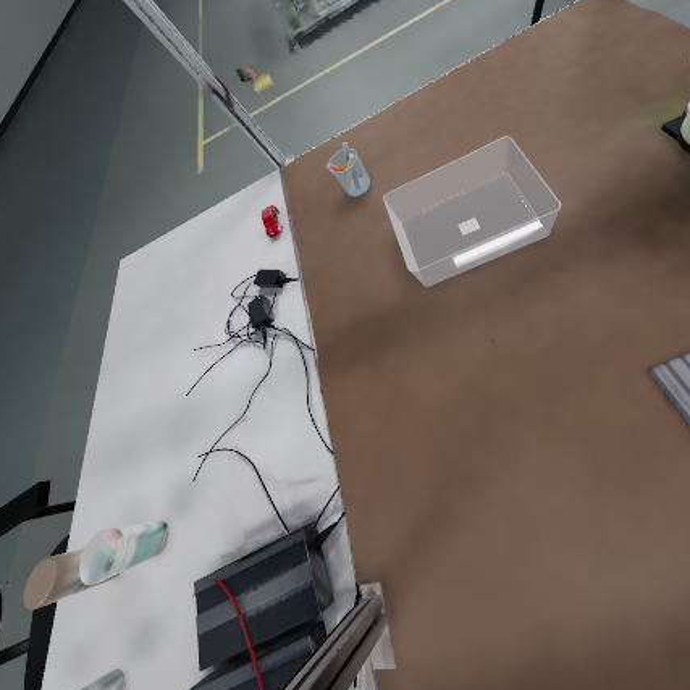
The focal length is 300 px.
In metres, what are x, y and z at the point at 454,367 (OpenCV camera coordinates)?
(0.240, 0.032, 0.586)

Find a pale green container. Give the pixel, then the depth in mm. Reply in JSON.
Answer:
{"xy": [131, 548], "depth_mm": 776}

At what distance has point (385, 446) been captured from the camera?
2.061ft

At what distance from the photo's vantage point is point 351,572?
61.6 centimetres

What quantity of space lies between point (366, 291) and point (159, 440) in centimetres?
65.4

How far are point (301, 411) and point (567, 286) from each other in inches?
24.95

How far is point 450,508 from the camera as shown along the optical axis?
0.55 metres

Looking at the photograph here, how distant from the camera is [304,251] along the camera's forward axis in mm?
880

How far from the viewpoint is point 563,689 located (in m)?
0.43

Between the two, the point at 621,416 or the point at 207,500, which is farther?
the point at 207,500

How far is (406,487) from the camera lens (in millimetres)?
592

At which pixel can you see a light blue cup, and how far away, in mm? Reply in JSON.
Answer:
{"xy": [356, 172], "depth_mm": 761}

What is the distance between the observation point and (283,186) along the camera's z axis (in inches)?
39.82

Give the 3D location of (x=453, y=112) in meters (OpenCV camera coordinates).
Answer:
(0.339, -0.718, 0.736)

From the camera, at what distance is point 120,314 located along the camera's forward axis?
4.016 ft

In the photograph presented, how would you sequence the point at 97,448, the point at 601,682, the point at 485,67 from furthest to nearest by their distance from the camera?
the point at 97,448 > the point at 485,67 > the point at 601,682

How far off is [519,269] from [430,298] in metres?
0.20

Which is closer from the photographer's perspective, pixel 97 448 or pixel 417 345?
pixel 417 345

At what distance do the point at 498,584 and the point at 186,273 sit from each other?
1.16 m

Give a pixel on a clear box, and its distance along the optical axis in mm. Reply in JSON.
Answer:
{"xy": [433, 230], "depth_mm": 677}
